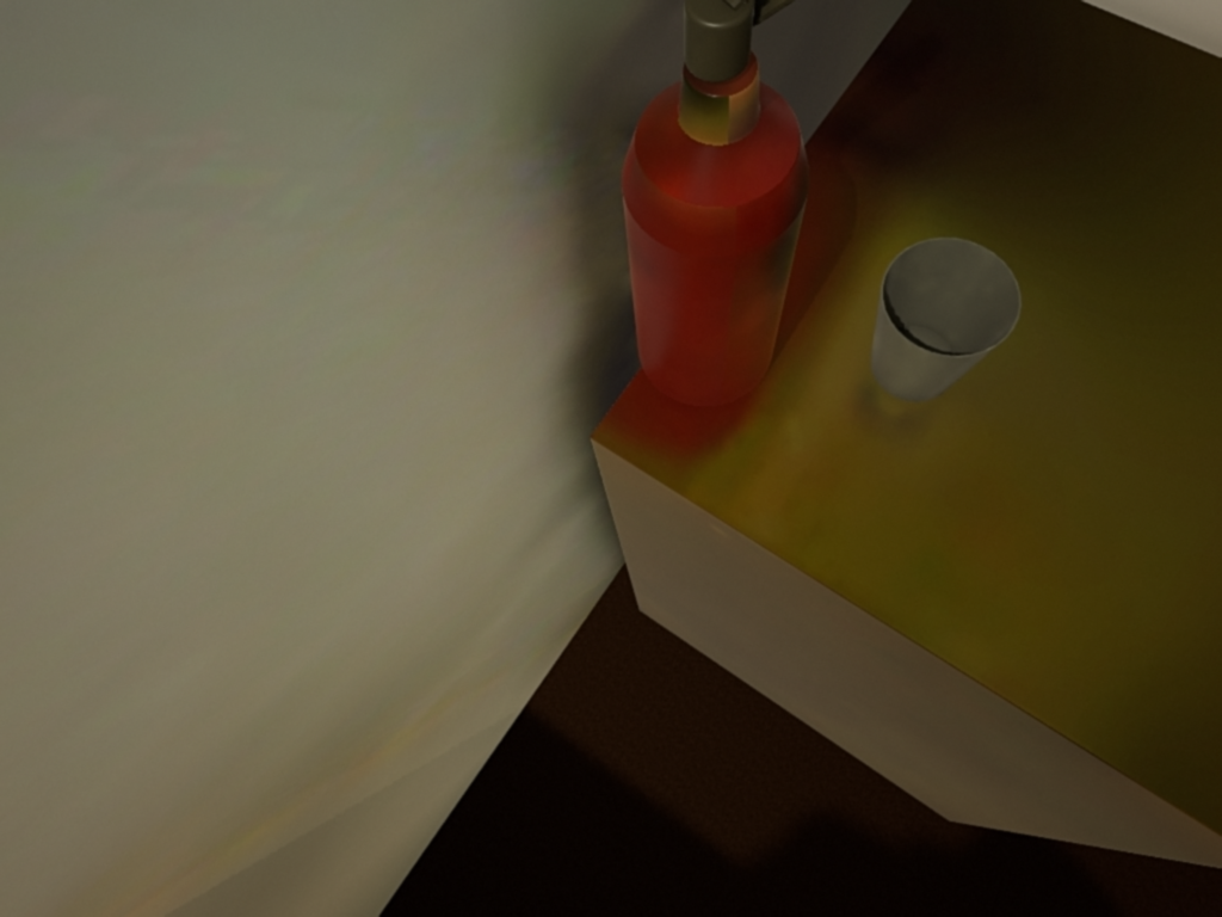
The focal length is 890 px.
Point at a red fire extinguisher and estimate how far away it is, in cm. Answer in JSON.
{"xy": [732, 177], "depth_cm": 35.2}
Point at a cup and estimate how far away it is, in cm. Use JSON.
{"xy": [962, 288], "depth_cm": 49.7}
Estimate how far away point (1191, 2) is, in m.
0.750
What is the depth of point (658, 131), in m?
0.360
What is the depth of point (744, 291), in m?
0.409
